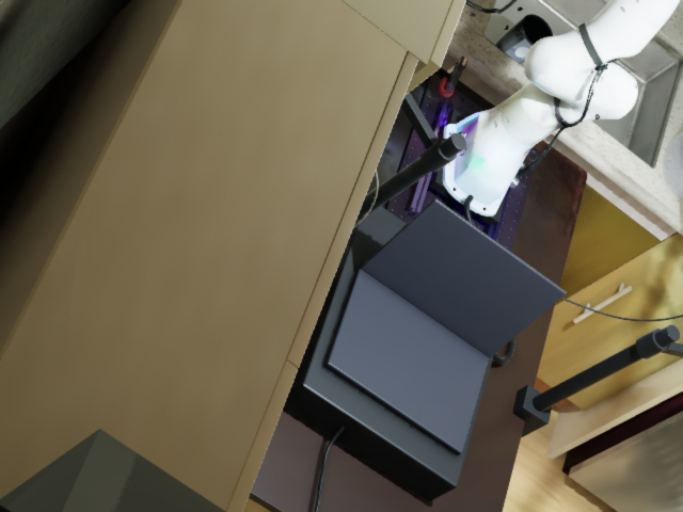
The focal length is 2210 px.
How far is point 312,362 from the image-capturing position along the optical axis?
13.446 feet

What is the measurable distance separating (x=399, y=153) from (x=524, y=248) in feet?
1.145

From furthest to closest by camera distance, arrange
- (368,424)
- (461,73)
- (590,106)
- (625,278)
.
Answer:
(625,278), (461,73), (590,106), (368,424)

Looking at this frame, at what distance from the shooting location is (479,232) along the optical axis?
13.631 ft

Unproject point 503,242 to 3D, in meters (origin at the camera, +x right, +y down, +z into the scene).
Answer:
(0.340, -0.028, 4.644)

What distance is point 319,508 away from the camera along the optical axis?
4.083 metres

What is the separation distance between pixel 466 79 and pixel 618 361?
0.899 m

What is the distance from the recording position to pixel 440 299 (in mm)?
4264

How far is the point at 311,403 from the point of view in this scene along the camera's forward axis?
4.100m

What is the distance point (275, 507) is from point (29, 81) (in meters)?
1.122

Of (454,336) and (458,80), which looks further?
(458,80)

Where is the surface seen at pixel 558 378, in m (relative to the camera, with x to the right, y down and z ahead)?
(0.550, 0.310, 5.594)

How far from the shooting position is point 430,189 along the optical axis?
458.1 cm

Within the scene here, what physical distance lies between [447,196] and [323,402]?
67.2 cm

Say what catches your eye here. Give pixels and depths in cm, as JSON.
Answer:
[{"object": "open laptop", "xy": [462, 289], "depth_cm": 424.3}]

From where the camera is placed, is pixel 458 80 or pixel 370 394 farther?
pixel 458 80

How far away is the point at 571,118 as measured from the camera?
444.7cm

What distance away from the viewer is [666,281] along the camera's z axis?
17.077 ft
